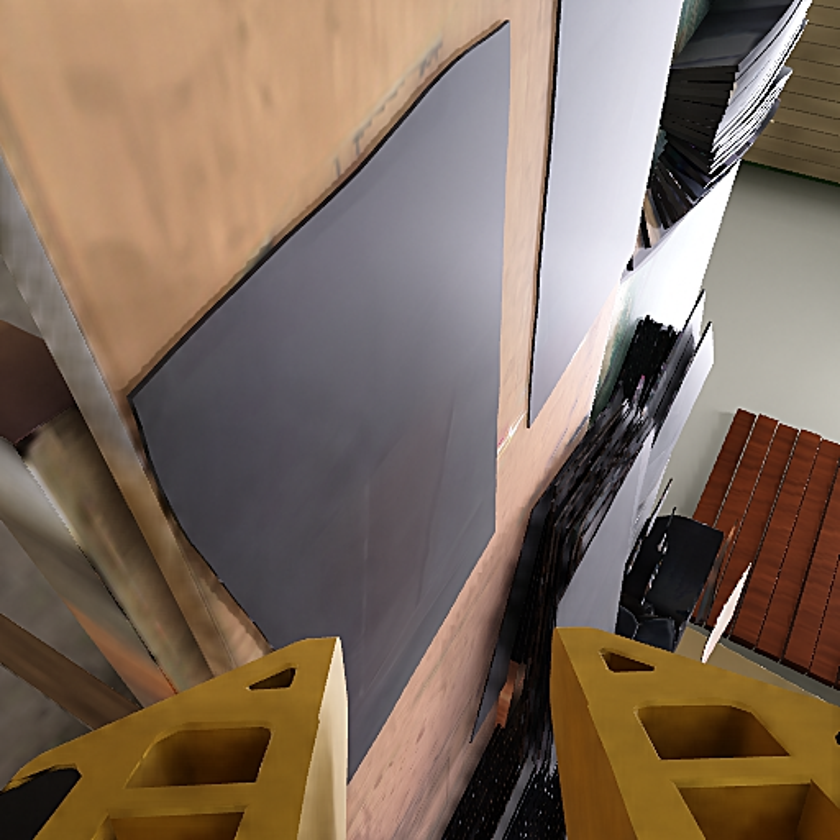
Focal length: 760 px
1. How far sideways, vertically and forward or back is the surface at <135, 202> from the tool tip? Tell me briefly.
Head 1.6 inches left, 1.9 inches up and 1.4 inches forward.
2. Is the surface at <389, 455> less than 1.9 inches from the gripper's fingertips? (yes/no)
No
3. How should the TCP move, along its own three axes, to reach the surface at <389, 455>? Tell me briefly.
You'd move 0.4 inches left, 1.5 inches down and 4.4 inches forward.
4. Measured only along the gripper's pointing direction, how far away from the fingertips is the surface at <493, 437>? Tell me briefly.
Around 7.5 inches forward.
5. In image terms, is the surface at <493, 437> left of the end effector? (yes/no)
No
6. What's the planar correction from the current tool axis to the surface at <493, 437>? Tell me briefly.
It's 1.1 inches right and 3.2 inches down.
